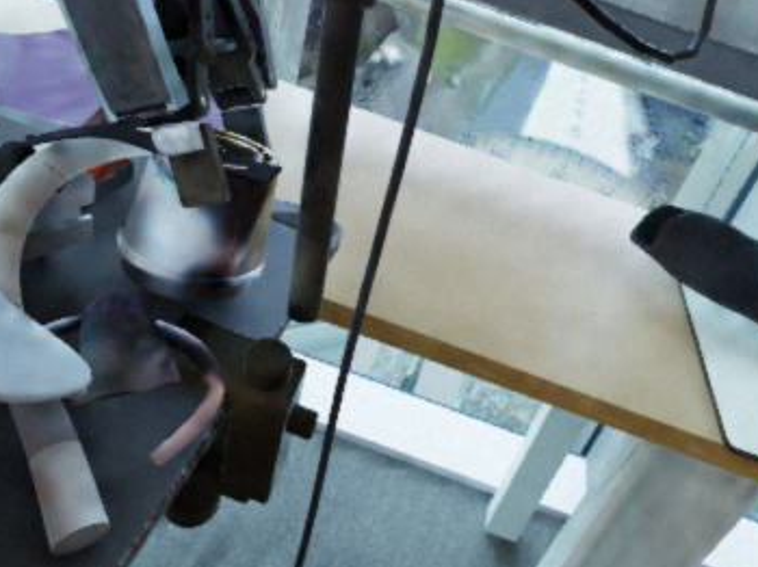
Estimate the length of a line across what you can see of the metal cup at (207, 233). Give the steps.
Real size ≈ 6.4 cm
Edges: (128, 219), (263, 243)
Apparent size = √((263 - 128)² + (243 - 219)²) = 137 px
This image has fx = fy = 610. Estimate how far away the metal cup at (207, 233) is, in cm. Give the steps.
Distance from the camera = focal length × real size / apparent size = 610 × 6.4 / 137 = 28.5 cm
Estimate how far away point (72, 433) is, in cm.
22.5
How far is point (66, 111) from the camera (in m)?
0.657
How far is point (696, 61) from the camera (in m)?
0.837
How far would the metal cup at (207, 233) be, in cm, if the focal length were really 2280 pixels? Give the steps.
Distance from the camera = focal length × real size / apparent size = 2280 × 6.4 / 137 = 106.5 cm
